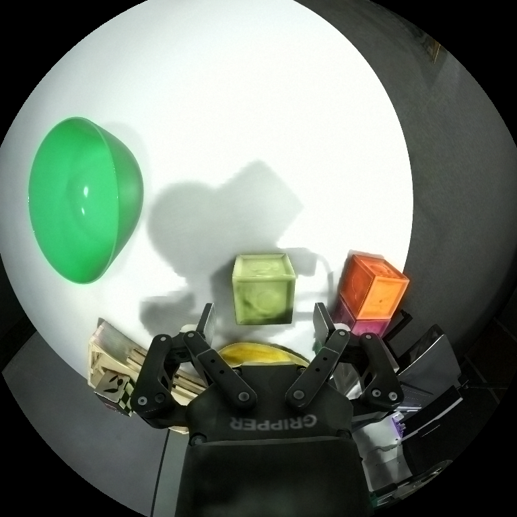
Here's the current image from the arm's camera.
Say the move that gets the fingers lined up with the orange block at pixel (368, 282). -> 10.6 centimetres to the right and 1.5 centimetres up.
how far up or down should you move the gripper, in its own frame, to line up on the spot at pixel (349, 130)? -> 16.9 centimetres up.
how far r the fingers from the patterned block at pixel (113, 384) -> 41.2 centimetres.
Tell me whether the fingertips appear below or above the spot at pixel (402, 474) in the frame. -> Above.
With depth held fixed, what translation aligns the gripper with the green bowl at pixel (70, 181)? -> 22.9 centimetres to the left and 13.6 centimetres up.
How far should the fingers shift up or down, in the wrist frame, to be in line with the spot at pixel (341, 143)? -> 15.2 centimetres up.
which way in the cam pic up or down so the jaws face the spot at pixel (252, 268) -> Up.
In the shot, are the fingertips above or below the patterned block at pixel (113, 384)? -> Above.
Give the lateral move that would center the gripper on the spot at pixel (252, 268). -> 1.1 centimetres to the left.
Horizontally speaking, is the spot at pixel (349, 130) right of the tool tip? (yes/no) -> Yes.
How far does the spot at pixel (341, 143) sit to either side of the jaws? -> 8.0 centimetres to the right.
